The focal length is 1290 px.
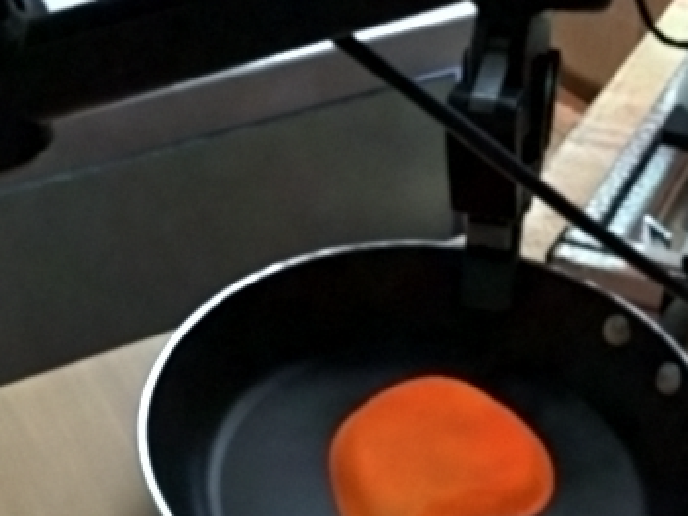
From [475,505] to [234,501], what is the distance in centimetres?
8.6

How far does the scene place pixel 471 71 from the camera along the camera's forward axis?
0.487 meters

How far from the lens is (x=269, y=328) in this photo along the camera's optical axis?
1.736 feet

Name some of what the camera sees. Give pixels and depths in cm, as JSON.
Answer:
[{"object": "orange blob", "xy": [479, 454], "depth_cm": 47.5}, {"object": "black pan", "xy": [294, 354], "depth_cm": 53.3}]

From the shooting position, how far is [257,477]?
0.480 metres

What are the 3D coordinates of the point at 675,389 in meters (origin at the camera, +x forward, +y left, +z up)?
(0.486, -0.124, -0.049)

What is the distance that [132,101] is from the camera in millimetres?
765

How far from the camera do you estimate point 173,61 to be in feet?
0.916

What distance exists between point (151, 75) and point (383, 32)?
0.566m

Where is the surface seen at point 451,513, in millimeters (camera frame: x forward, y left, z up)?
(461, -38, -89)

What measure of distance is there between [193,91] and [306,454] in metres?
0.349

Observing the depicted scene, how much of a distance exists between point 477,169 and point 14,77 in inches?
9.58

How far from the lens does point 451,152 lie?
480 mm

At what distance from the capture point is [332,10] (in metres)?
0.282

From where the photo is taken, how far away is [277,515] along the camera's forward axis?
46.5 centimetres
